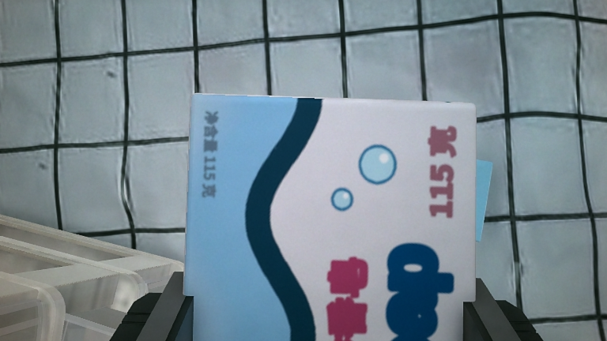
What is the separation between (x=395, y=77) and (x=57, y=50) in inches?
7.19

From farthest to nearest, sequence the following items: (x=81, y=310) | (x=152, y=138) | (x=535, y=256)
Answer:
1. (x=152, y=138)
2. (x=535, y=256)
3. (x=81, y=310)

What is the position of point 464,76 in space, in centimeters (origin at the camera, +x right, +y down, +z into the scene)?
(7.8, -4.5, 33.2)

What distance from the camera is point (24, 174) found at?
0.37 meters

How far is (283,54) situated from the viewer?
1.144ft

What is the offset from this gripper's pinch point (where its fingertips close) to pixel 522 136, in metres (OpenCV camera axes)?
(0.097, -0.049, 0.168)

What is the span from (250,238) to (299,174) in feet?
0.05

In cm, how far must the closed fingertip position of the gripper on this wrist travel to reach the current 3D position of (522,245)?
19.1

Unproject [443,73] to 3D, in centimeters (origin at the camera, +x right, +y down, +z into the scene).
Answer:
(6.8, -4.7, 33.5)

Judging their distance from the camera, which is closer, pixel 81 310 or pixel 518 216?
pixel 81 310

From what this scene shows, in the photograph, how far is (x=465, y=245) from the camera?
0.14 meters

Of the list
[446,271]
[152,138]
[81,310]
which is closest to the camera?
[446,271]

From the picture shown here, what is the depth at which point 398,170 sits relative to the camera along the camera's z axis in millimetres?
138

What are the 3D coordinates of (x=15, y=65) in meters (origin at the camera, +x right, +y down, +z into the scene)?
(-0.157, -0.058, 0.375)

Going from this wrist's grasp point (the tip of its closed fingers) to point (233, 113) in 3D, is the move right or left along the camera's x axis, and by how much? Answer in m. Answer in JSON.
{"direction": "left", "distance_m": 0.019}

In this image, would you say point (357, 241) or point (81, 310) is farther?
point (81, 310)

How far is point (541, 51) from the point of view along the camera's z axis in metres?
0.32

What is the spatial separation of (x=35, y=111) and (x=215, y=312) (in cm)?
27.2

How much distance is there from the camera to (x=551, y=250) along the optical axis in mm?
316

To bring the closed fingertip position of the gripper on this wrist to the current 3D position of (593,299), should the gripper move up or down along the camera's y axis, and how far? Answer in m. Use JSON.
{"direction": "down", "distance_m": 0.027}

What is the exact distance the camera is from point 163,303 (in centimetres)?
13.3

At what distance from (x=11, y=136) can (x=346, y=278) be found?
291 mm

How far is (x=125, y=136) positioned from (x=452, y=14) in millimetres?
178

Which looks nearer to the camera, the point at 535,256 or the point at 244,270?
the point at 244,270

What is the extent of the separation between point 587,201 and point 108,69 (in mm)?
250

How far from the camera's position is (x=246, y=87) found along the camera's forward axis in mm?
352

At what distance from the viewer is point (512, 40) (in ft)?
1.07
